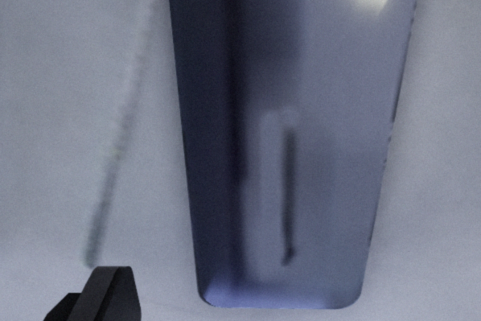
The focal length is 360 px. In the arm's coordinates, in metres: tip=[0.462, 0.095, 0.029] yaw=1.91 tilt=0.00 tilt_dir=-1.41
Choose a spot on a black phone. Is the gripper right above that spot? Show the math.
Black phone: at (273, 117)
Going straight down, the gripper lands at: (294, 167)
Gap right in the image ≈ -0.008 m
Gap up in the image ≈ 0.021 m
Image right, in the arm's axes = (cos(yaw), sin(yaw)) = (cos(1.91), sin(1.91)) = (-0.333, 0.943)
Image up, in the arm's axes = (-sin(yaw), cos(yaw)) = (-0.943, -0.333)
Move = gap right × image right + gap up × image up = -0.008 × (-0.333, 0.943) + 0.021 × (-0.943, -0.333) = (-0.017, -0.015) m
New position = tip + move = (0.462, 0.095) + (-0.017, -0.015) = (0.445, 0.080) m
Distance to move = √((-0.017)² + (-0.015)²) = 0.023 m
Lined up (within 0.02 m)? 0.023 ≥ 0.02, so no
